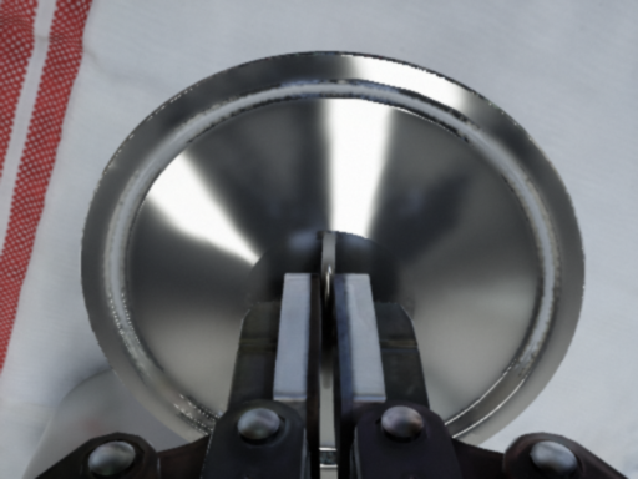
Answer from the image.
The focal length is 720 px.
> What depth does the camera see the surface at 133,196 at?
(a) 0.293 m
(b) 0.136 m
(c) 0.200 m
b
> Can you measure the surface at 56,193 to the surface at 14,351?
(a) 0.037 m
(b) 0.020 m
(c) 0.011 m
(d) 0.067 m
d
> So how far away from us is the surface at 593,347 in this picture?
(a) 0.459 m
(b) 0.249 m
b
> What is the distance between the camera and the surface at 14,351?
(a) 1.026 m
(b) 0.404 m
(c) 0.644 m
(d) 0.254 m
d
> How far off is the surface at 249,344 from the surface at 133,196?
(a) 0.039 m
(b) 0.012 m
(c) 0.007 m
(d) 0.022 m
a
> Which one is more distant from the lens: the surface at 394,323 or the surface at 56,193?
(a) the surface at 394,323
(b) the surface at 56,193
b
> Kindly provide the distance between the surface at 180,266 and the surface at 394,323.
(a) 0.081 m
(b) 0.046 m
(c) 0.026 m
b
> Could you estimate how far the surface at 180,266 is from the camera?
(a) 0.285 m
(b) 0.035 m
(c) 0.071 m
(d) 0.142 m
d
